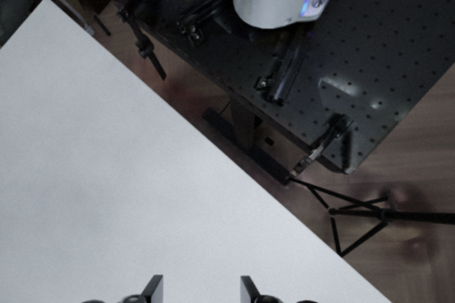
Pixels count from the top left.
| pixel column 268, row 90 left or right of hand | right |
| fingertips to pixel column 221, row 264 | 29.7 cm |
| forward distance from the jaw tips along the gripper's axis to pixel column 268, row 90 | 20.6 cm |
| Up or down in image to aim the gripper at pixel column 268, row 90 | up |
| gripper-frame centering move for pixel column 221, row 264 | right 3.2 cm, down 7.0 cm |
